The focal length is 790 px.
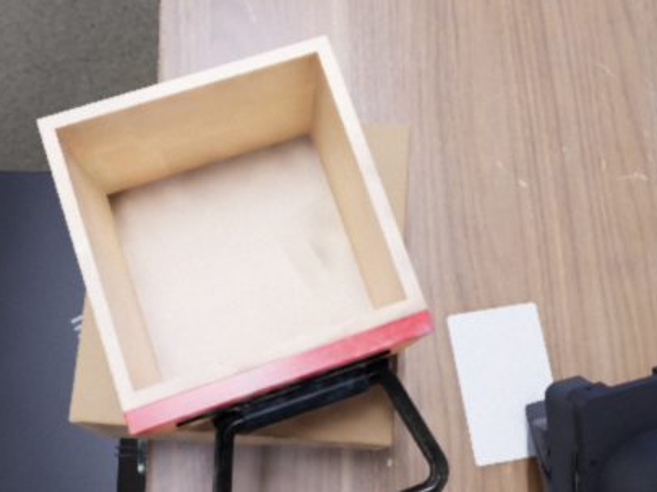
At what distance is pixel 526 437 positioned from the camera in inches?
17.55

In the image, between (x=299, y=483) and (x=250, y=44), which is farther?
(x=250, y=44)

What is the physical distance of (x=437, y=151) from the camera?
19.27 inches

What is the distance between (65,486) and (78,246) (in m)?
0.846

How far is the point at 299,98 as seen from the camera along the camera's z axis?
34.1 centimetres

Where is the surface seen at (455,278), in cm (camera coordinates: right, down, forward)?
(7.6, 1.9, 47.0)

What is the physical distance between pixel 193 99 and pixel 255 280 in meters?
0.097

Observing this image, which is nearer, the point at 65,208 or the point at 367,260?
the point at 65,208

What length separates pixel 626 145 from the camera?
49.6 centimetres

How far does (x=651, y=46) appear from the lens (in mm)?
514

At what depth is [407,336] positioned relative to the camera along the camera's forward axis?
281mm

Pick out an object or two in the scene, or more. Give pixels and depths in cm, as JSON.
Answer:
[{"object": "wooden drawer", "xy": [283, 236], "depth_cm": 37.5}, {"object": "white card", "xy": [508, 354], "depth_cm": 45.7}]

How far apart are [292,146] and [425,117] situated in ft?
0.456

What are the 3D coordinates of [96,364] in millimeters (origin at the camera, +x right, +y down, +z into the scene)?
(-107, 55, 360)

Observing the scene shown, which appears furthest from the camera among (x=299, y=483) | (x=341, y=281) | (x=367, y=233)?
(x=299, y=483)

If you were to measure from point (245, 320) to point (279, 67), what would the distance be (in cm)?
12.1

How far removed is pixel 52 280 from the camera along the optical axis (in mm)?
1091

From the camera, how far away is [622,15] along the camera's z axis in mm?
519
